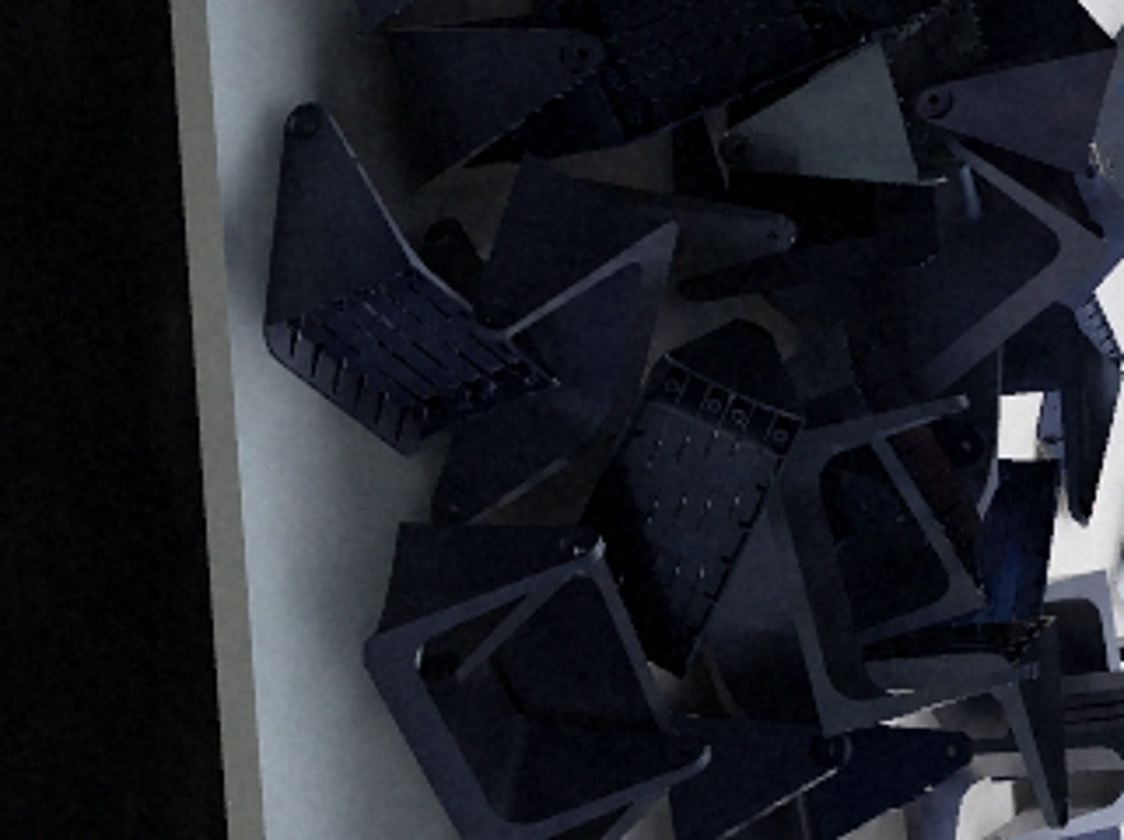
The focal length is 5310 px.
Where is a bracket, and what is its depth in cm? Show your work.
Position in the image: (702, 407)
Endpoints: (613, 451), (759, 521)
Size in the image = sqrt((759 - 613)**2 + (521 - 451)**2) = 162 px
True size ~ 7.3 cm
Distance from the camera = focal length * true size / size in the image = 5310 * 7.3 / 162 = 239.3 cm
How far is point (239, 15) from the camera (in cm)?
220.1
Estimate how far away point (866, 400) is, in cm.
255.0
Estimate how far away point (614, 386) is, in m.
2.317
